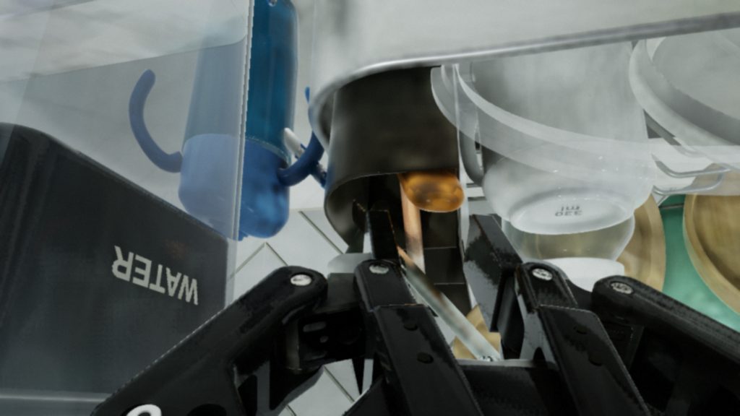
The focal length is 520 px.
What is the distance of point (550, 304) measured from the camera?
114 mm

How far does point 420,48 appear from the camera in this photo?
17.9 cm

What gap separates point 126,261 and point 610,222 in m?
0.221

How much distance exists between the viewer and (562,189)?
229 mm

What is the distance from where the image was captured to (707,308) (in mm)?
359

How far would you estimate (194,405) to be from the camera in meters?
0.080

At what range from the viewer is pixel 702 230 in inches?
14.43

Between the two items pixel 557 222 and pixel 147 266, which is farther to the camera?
pixel 557 222

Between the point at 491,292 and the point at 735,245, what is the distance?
0.300 metres

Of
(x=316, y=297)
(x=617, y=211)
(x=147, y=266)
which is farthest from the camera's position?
(x=617, y=211)

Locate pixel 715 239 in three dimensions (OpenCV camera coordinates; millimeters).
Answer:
(239, 22, 360)

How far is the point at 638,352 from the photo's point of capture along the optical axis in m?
0.129

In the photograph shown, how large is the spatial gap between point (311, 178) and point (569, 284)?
467 millimetres

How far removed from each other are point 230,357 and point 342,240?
554 mm

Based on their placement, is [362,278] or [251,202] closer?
[362,278]

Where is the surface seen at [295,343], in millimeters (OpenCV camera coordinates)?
(-17, 31, 117)

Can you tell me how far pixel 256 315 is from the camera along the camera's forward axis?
0.340ft
